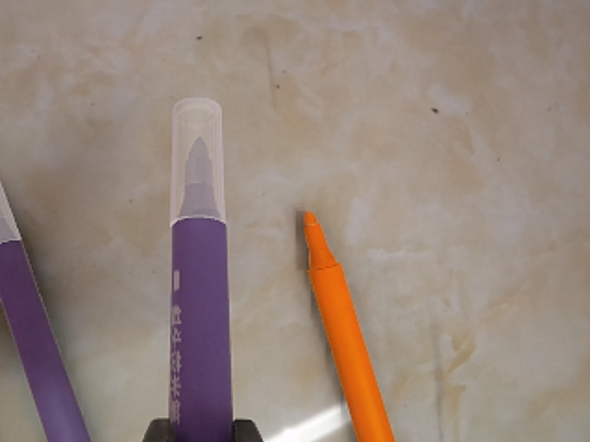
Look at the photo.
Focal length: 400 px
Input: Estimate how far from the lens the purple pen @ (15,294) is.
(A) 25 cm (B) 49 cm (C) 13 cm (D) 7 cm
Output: C
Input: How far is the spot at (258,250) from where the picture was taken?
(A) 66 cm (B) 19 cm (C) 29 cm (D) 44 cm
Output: B
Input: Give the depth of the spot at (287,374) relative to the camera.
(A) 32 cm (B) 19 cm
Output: B
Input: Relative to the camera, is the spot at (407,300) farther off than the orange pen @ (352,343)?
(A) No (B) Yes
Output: B
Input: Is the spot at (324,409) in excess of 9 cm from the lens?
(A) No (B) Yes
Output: B
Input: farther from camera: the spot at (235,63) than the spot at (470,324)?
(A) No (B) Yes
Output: A
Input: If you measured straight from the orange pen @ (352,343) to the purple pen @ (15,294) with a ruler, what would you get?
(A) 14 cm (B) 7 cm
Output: A
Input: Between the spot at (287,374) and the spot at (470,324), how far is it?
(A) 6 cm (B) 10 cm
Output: B
